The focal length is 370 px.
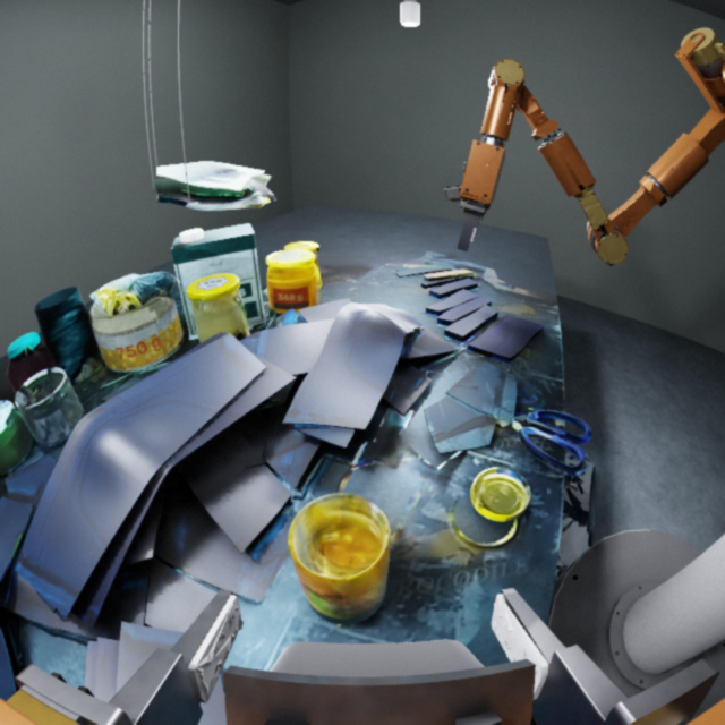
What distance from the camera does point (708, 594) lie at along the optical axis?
11.19 inches

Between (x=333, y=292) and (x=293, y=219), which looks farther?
(x=293, y=219)

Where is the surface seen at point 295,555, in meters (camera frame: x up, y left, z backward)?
(-0.110, 0.038, -0.187)

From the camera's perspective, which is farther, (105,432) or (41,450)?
(41,450)

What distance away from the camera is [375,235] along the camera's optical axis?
3.494 ft

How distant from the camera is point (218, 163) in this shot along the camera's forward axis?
39.1cm

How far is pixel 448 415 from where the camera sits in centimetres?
39.6

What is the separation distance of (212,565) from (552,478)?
33.3cm

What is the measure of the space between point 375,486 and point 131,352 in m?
0.398

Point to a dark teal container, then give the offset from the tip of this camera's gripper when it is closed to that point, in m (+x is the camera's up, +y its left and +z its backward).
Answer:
(69, 338), offset (0.120, 0.437, -0.327)

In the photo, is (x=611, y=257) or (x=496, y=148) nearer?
(x=496, y=148)

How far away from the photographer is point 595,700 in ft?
0.136

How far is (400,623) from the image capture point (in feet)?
0.741

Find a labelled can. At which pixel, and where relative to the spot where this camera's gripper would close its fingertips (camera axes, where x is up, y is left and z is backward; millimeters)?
(119, 341), offset (114, 354, -355)

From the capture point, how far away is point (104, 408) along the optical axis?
0.836 feet

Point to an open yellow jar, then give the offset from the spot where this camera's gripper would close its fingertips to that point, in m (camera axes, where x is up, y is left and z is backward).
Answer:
[355, 552], offset (-0.042, 0.007, -0.122)

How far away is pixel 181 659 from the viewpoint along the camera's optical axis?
2.37 inches

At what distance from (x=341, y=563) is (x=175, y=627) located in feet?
0.481

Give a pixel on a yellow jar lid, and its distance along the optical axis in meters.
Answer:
[504,484], 0.330 meters

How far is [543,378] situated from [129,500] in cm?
50.0

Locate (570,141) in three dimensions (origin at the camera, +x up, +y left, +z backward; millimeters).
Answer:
(345, -324, -438)
